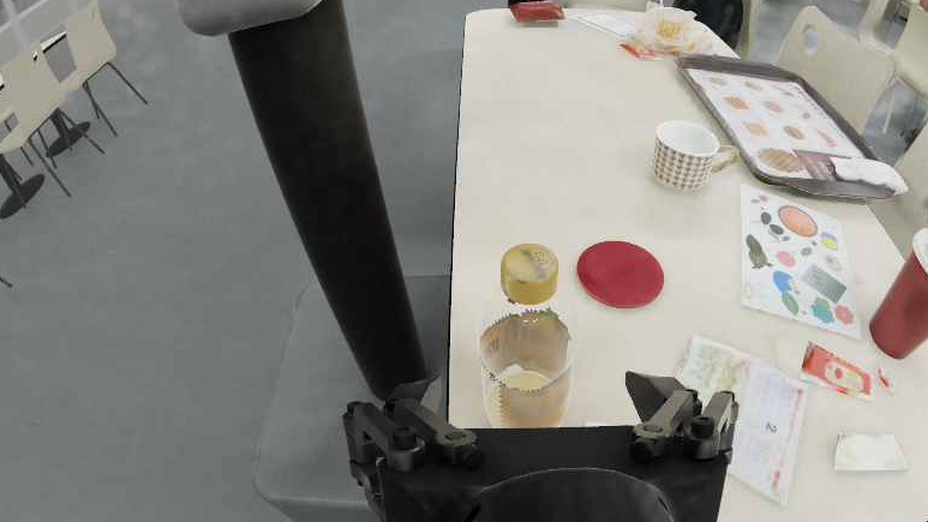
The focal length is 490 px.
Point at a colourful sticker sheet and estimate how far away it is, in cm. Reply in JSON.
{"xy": [816, 280], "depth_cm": 47.2}
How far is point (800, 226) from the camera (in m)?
0.53
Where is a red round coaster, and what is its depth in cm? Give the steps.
Location: (629, 280)
Edges: (576, 274), (663, 274)
Apparent size = 663 - 576 = 87 px
Actual size ≈ 8.9 cm
Distance = focal length * actual size / apparent size = 490 * 8.9 / 87 = 50.1 cm
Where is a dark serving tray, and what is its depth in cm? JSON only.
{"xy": [712, 63], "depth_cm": 79.7}
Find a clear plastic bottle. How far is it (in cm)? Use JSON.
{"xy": [548, 336], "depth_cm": 25.9}
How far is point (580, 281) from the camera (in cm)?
46.8
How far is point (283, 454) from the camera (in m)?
0.86
